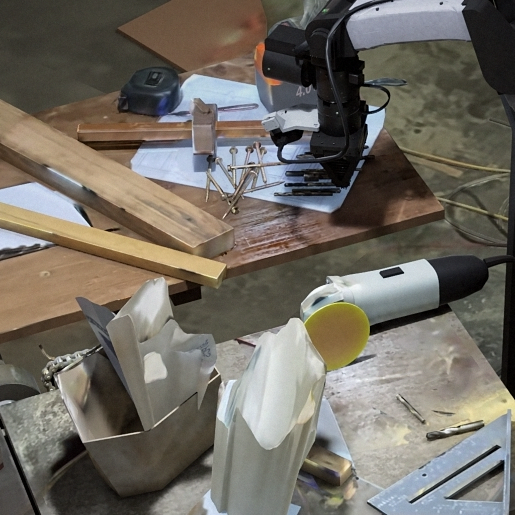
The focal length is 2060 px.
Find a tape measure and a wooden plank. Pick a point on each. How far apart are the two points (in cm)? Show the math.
Tape measure: pixel (144, 90), depth ≈ 306.5 cm
Wooden plank: pixel (191, 228), depth ≈ 282.3 cm
Offset across the image ≈ 22.3 cm
Depth offset = 306.5 − 282.3 = 24.2 cm
Distance = √(offset across the image² + depth offset²) = √(22.3² + 24.2²) = 32.9 cm
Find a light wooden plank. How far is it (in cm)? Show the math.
Position in the image: (67, 236)
Edge pixels: (108, 258), (115, 233)
Apparent span = √((115 − 108)² + (258 − 233)²) = 26 px
Actual span ≈ 3.7 cm
Depth = focal length × actual span / apparent span = 2060 × 3.7 / 26 = 293.2 cm
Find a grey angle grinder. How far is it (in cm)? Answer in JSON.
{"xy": [389, 290], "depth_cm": 268.2}
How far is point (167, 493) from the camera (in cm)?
250.2
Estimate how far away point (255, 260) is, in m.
2.816
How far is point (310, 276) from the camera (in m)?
4.153
